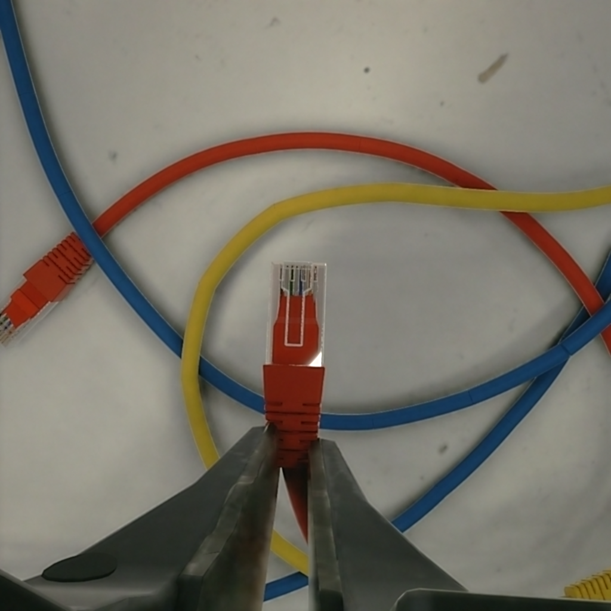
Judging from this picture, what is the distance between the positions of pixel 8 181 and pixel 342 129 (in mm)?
110

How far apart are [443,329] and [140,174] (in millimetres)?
111

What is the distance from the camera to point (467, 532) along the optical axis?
235 mm

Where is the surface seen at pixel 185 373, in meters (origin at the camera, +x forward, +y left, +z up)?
(0.215, 0.037, -0.021)

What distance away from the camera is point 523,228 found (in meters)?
0.211

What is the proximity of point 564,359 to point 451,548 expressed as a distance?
0.252 ft

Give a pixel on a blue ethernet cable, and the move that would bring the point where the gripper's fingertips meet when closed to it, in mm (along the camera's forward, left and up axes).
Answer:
(19, 78), offset (70, 85, 94)

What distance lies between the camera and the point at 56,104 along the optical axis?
0.727 feet

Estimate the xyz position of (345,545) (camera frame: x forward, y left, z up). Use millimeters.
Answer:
(88, -5, -30)

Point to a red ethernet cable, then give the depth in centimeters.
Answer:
(210, 153), 21.5 centimeters

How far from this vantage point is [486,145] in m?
0.219

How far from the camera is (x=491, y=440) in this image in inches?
8.87

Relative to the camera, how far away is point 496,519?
23.4 centimetres

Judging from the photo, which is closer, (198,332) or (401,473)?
(198,332)

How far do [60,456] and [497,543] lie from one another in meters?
0.152

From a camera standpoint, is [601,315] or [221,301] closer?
[601,315]

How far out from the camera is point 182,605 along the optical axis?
0.071m

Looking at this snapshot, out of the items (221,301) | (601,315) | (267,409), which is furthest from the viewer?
(221,301)

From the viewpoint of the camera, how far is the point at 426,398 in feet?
0.754

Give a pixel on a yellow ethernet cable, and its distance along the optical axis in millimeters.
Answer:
(225, 255), 199 millimeters
